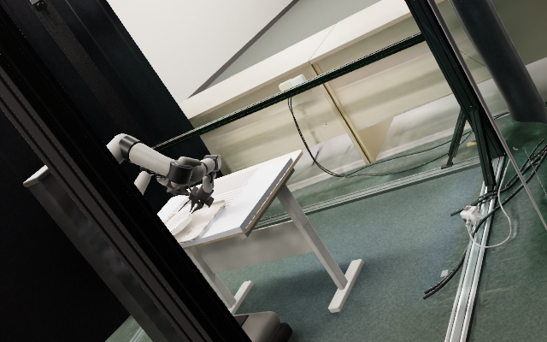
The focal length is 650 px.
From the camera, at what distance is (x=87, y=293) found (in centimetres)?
391.1

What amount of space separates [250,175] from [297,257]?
0.77 m

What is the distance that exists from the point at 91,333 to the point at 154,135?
1.32 meters

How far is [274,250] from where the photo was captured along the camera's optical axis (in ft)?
9.91

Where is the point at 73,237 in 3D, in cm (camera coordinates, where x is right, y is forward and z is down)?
(-74.9, 243.9, 24.8)

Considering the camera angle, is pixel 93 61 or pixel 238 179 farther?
pixel 93 61

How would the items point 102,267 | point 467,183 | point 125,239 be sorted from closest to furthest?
point 125,239, point 102,267, point 467,183

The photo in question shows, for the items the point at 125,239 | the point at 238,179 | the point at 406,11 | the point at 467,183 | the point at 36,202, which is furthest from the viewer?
the point at 36,202

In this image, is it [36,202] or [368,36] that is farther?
[36,202]

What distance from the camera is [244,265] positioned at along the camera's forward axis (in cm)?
317.7

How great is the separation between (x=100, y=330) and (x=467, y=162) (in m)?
2.35

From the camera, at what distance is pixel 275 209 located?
421.9 centimetres

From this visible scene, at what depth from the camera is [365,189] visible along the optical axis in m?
3.68

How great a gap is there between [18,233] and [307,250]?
1778 mm

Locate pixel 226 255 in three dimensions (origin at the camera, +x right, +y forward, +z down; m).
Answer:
(-0.228, 3.191, 0.412)

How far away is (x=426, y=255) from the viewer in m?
2.83

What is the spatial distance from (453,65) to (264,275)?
4.805ft

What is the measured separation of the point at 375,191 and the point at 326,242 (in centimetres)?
40.7

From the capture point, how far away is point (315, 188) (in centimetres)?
414.8

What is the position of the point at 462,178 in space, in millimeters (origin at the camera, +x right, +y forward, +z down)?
(935, 3222, 36)

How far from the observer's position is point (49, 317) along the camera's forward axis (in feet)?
12.34

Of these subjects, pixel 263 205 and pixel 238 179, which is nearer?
pixel 263 205

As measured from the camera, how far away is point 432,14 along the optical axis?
9.533ft
